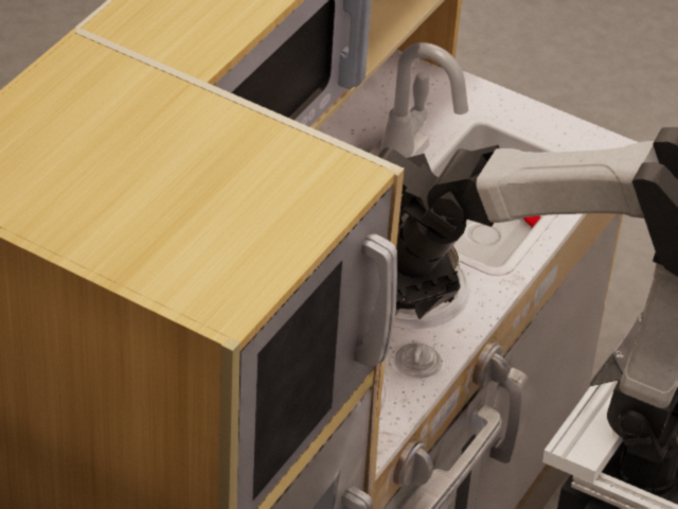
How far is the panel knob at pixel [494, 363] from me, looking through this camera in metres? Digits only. 2.49
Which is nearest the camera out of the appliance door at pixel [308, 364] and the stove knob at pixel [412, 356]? appliance door
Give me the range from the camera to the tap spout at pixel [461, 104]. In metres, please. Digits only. 2.57
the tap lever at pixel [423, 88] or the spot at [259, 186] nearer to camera spot at [259, 186]
